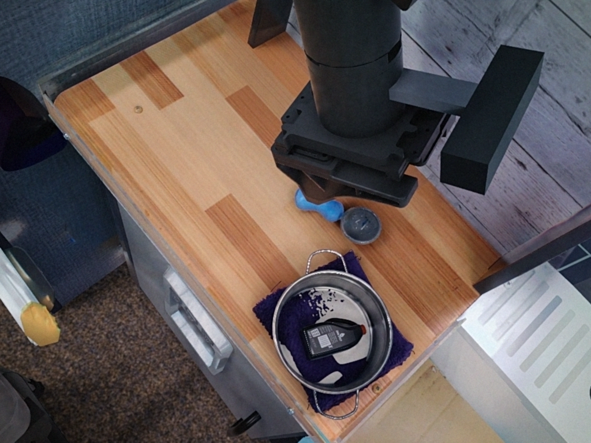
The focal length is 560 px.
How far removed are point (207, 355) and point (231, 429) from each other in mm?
99

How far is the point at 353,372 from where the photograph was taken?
0.448m

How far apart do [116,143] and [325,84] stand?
24.8cm

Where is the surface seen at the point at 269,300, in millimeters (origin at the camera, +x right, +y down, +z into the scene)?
(-21, 64, 454)

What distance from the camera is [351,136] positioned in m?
0.347

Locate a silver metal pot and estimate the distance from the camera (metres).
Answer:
[380,342], 0.448 metres

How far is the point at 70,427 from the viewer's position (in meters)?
0.864

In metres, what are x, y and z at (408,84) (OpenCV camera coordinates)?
(0.065, -0.079, 0.322)

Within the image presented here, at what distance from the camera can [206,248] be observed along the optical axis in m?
0.474

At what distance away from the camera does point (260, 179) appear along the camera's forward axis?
50.8 centimetres

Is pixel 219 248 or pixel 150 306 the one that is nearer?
pixel 219 248

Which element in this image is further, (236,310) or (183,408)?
(183,408)

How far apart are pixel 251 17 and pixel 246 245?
0.251 m

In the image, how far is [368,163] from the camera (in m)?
0.343

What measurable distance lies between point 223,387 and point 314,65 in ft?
1.921

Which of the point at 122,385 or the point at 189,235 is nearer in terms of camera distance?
the point at 189,235

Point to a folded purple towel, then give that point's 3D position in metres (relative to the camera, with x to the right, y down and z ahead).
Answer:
[293, 317], at (-0.002, 0.079, 0.454)

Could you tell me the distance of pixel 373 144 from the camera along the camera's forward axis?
0.342m

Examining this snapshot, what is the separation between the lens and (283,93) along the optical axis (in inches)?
21.60
